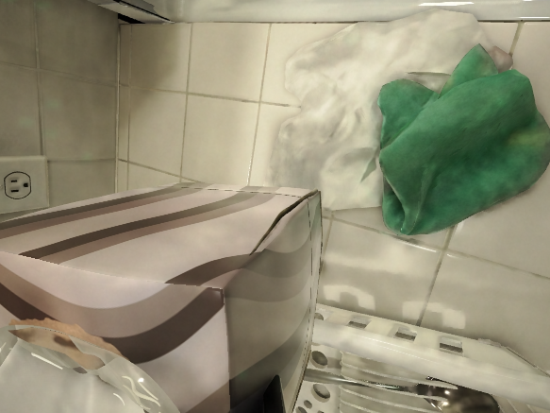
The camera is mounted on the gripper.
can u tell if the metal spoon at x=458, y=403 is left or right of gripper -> right
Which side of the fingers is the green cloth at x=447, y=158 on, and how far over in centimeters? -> right 16.7
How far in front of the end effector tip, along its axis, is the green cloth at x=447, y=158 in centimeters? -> 15.8
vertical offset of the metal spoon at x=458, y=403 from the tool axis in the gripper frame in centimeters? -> down 11.8
